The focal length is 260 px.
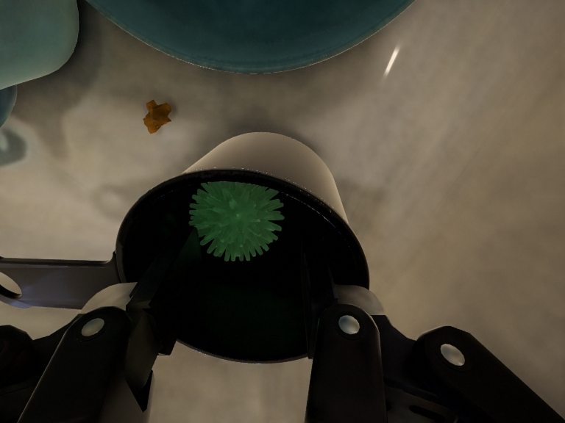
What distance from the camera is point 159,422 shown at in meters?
0.13

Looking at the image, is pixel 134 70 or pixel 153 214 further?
pixel 134 70

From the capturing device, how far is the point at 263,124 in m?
0.14

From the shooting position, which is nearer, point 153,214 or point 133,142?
point 153,214

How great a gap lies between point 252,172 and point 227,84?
0.292ft

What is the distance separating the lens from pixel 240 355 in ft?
0.33

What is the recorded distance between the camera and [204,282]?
0.389 feet

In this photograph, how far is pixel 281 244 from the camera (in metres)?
0.14

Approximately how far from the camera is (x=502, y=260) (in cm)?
8.8

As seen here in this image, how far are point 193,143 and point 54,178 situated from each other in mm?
92

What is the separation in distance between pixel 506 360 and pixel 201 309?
0.10 metres

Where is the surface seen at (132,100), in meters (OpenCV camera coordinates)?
(-0.078, -0.058, 0.136)

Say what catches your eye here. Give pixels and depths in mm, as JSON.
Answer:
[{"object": "green spiky ball", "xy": [238, 202], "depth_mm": 104}]

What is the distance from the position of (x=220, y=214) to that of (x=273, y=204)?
0.02 m

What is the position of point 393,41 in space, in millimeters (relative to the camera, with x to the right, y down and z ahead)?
(50, -76, 117)

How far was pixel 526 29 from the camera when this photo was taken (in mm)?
95

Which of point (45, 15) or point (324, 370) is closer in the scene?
point (324, 370)

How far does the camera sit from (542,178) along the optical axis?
0.08 m
